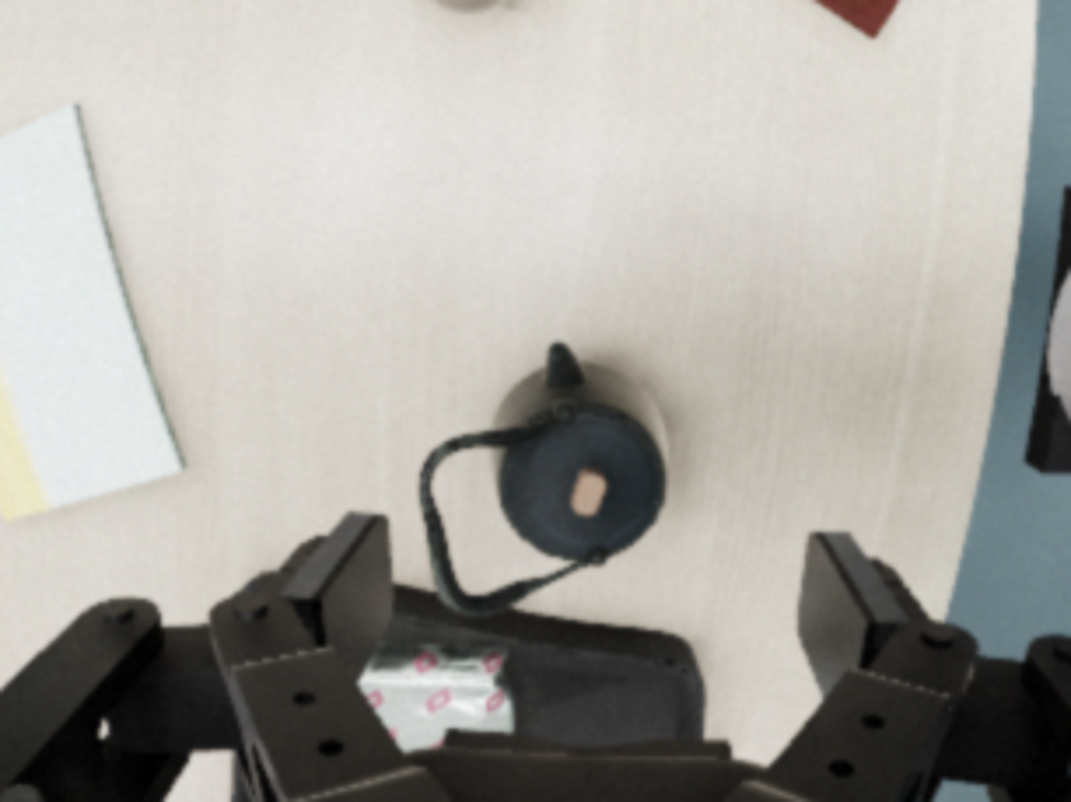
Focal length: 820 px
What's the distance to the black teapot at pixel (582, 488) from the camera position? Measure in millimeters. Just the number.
360
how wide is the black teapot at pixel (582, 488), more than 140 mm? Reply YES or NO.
NO
